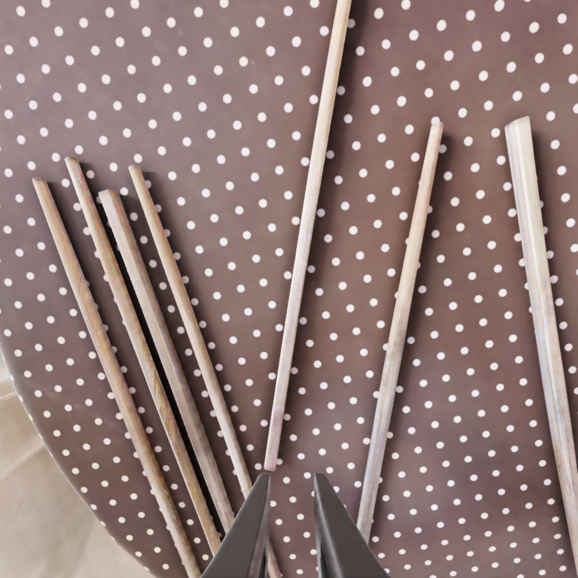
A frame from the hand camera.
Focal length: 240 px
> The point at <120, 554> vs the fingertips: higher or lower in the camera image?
The point at <120, 554> is lower in the camera image.
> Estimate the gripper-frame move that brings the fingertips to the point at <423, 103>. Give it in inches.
Measured from the fingertips in the tool frame, the point at <423, 103> lies 2.3 in to the right, 5.5 in up and 1.9 in forward.
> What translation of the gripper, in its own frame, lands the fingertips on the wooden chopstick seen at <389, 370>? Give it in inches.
To get to the wooden chopstick seen at <389, 370>: 1.9 in to the right, 0.7 in up and 1.7 in forward.
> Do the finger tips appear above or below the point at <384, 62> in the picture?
In the picture, the finger tips are below the point at <384, 62>.
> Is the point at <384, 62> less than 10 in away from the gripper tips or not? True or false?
true
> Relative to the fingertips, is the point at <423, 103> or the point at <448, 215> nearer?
closer: the point at <448, 215>
